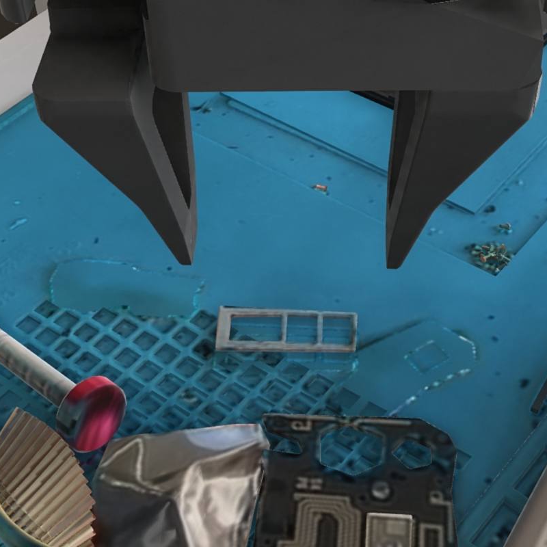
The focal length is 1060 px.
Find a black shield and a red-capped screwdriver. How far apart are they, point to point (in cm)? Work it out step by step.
Black shield: at (388, 509), depth ~ 25.3 cm
Red-capped screwdriver: at (94, 423), depth ~ 27.1 cm
Offset in the image plane ~ 7.4 cm
Depth offset = 27.1 - 25.3 = 1.8 cm
Total distance = sqrt(offset in the image plane**2 + depth offset**2) = sqrt(7.4**2 + 1.8**2) = 7.6 cm
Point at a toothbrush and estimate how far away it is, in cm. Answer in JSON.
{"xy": [63, 508], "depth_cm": 25.0}
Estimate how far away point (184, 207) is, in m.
0.256
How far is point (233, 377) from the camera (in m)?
0.291
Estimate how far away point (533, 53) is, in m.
0.184
